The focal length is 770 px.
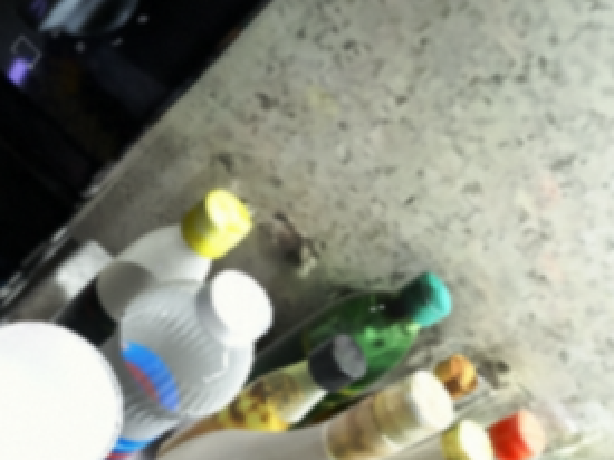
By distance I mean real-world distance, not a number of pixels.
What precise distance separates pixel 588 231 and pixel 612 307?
6.3 cm

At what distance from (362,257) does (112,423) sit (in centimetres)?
22.8

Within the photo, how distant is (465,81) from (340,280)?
0.19 m

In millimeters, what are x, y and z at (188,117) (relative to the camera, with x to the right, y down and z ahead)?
(-84, -80, 554)

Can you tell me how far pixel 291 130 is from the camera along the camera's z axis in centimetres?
53.2

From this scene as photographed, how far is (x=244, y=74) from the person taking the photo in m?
0.52

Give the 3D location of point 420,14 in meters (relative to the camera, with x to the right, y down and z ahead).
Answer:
(0.069, -0.129, 0.462)

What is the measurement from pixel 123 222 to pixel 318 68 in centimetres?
22.3

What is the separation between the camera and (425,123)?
0.50m

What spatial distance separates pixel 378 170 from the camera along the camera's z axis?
52.5 centimetres

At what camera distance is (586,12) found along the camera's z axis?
429 millimetres

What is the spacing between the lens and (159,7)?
1.241 feet

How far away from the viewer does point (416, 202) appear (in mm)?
527

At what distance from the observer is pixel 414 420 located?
348mm

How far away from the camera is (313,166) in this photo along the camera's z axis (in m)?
0.54

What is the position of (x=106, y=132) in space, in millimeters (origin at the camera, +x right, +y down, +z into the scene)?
(-104, -50, 404)
